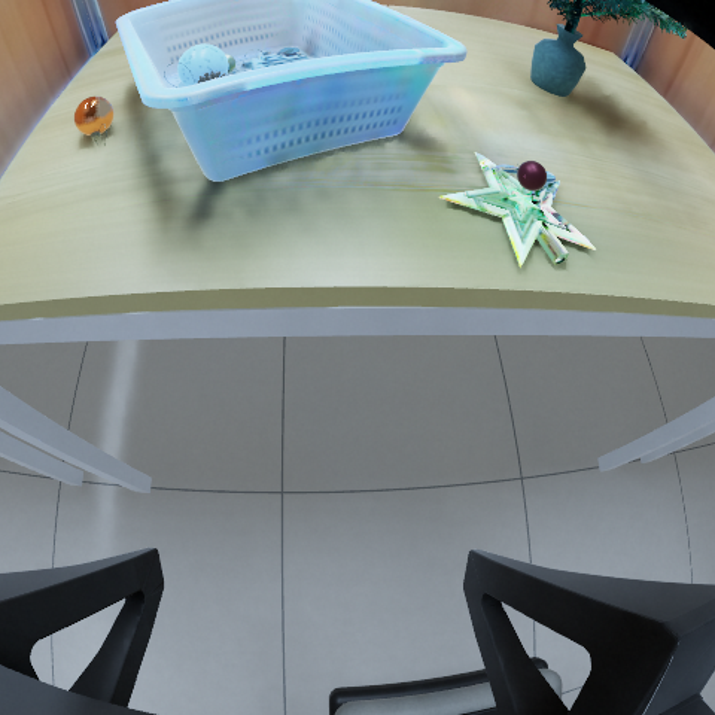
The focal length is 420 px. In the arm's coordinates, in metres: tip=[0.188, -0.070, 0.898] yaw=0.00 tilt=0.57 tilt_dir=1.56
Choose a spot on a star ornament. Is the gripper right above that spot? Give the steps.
Star ornament: at (504, 200)
Where the gripper would land: (316, 554)
Offset right in the image ≈ 0.158 m
Offset up in the image ≈ 0.265 m
Image right, in the arm's axes = (cos(yaw), sin(yaw)) = (cos(0.00), sin(0.00)) = (1.000, 0.000)
Image up, in the arm's axes = (-sin(yaw), cos(yaw)) = (0.000, 1.000)
Move = offset right · image right + offset up · image up = 0.158 · (1.000, 0.000) + 0.265 · (0.000, 1.000) = (0.158, 0.265) m
New position = tip + move = (0.188, -0.070) + (0.158, 0.265) = (0.346, 0.195) m
Length of the move = √(0.158² + 0.265²) = 0.309 m
Lined up (within 0.02 m)? 0.309 ≥ 0.02, so no
